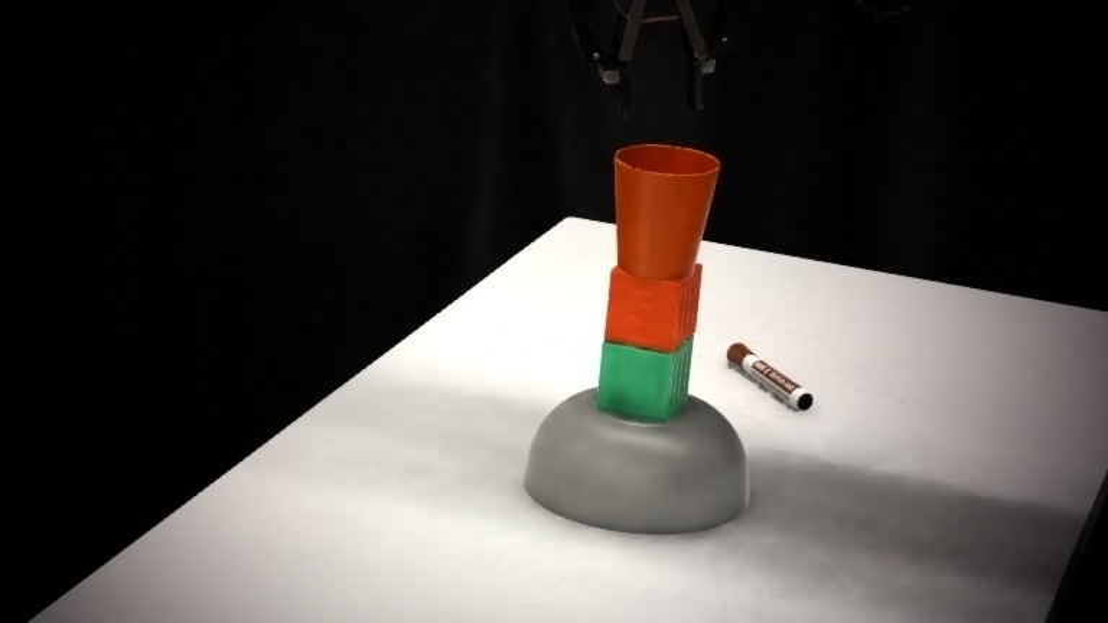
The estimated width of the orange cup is 0.07 meters.
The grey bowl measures 0.09 meters across.
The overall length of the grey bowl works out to 0.16 meters.
